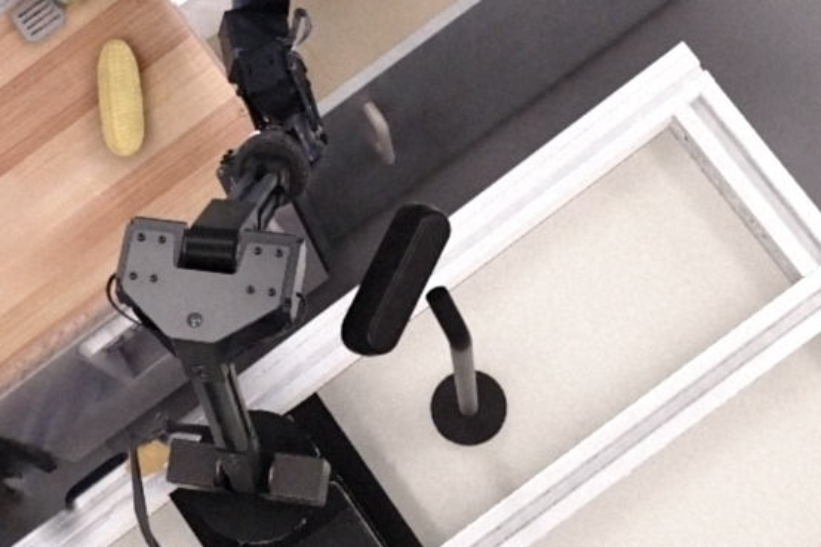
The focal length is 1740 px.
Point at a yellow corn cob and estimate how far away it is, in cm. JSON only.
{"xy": [119, 73], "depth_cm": 135.8}
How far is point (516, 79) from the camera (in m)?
1.761
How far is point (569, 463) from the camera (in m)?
1.315
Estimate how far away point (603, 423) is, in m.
1.354
